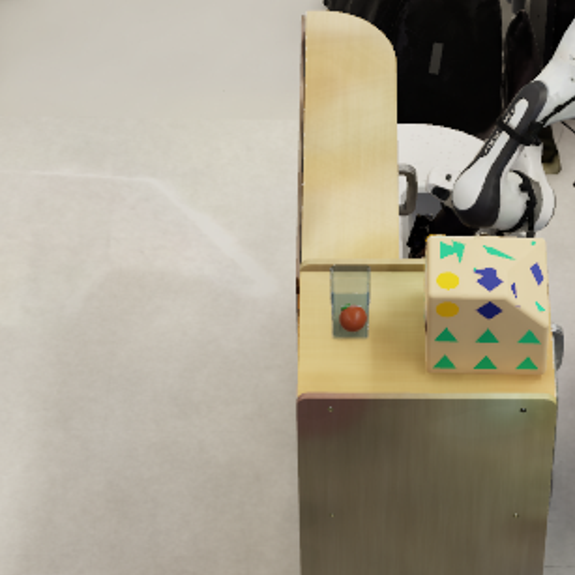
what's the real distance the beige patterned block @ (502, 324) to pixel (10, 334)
174 centimetres
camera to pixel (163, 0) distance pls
610 centimetres
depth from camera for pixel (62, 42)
601 centimetres
